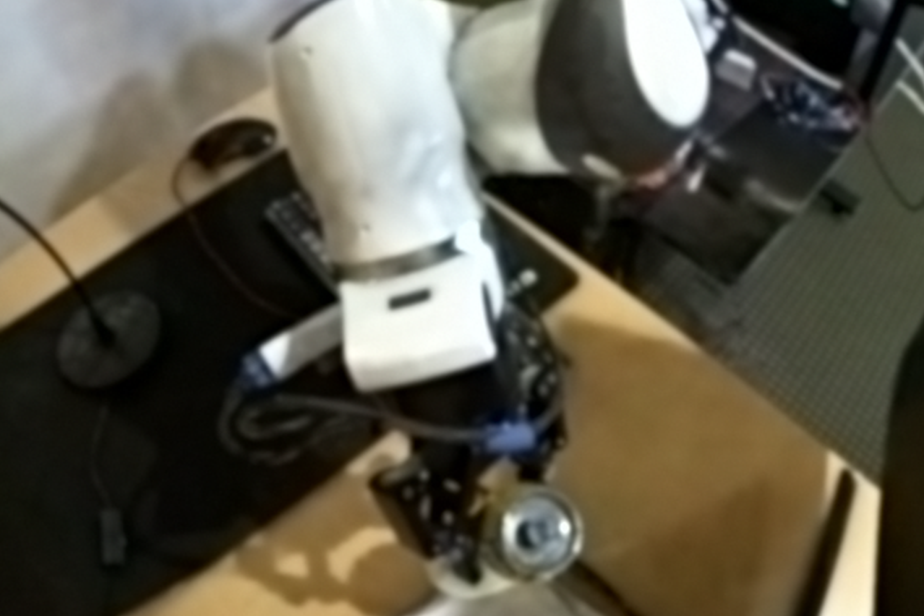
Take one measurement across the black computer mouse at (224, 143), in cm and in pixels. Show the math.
Actual size ≈ 12.0 cm
Edges: (189, 154), (277, 128)
Size in the image = √((277 - 189)² + (154 - 128)²) = 92 px
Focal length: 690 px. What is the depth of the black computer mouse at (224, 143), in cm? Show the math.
Depth = focal length · actual size / size in the image = 690 · 12.0 / 92 = 90.0 cm
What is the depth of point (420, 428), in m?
0.28
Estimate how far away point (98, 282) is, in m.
0.76
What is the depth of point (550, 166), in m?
0.34
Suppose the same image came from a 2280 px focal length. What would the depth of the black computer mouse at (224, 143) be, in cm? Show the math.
Depth = focal length · actual size / size in the image = 2280 · 12.0 / 92 = 297.4 cm
